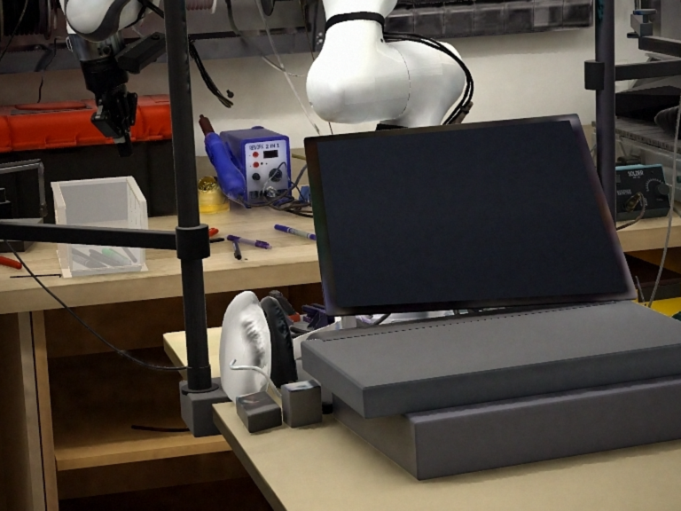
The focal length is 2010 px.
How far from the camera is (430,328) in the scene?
8.110 ft

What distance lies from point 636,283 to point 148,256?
2.859 feet

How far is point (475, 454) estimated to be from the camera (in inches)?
87.53

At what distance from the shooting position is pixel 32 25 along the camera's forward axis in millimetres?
3820

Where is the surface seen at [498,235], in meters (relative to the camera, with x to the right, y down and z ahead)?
(0.202, -0.025, 2.555)

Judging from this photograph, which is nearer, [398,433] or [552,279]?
[398,433]

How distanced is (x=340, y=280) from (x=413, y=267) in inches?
3.75

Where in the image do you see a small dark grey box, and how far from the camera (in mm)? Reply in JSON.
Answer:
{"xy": [309, 403], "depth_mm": 2458}

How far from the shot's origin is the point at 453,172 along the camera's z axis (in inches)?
101.30

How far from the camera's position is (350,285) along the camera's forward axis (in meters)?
2.502

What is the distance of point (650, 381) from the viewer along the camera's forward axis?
7.568ft

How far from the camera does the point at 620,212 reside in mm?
3563

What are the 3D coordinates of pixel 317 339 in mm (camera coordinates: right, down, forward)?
(-29, 103, 2455)

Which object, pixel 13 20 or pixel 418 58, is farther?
pixel 13 20

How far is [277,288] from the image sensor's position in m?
4.163

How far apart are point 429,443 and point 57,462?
1.318m

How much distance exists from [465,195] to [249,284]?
0.860 metres

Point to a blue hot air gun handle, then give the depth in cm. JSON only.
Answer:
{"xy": [226, 183], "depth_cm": 378.0}

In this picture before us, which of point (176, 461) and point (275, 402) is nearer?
point (275, 402)
